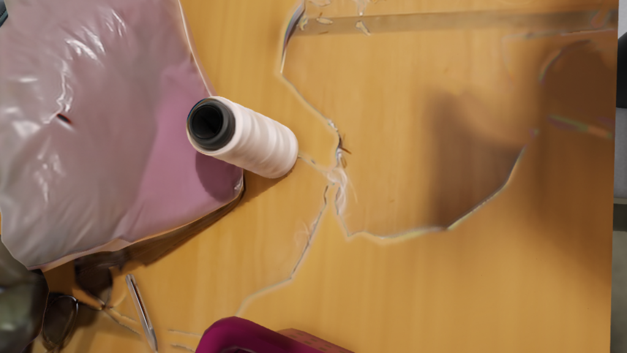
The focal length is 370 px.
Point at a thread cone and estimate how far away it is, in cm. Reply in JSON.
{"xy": [233, 136], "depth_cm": 22.9}
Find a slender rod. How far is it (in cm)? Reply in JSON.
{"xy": [137, 302], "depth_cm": 35.3}
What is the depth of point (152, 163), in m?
0.258
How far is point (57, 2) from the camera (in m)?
0.251
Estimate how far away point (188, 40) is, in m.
0.316
